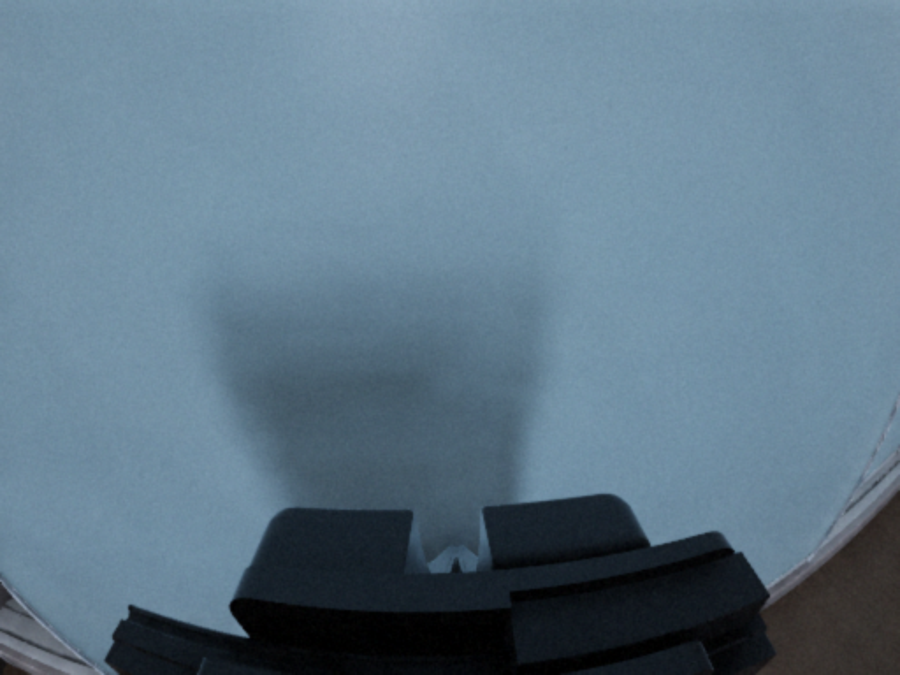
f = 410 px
What is the two-direction offset between the gripper axis and the surface at column 728, row 417? Spell it out. Answer: right: twelve centimetres, up: five centimetres
What is the two-direction offset between the gripper axis and the surface at column 663, row 428? Spell it out. Answer: right: eight centimetres, up: five centimetres
What is the two-direction offset between the gripper axis and the surface at column 820, row 169? Spell it out. Answer: right: fifteen centimetres, up: sixteen centimetres
remaining TCP advance to the surface at column 663, row 428? Spell it out. Answer: one centimetre
How much does the wrist need to advance for the fingertips to be even with the surface at column 820, row 169? Spell it out. Answer: two centimetres
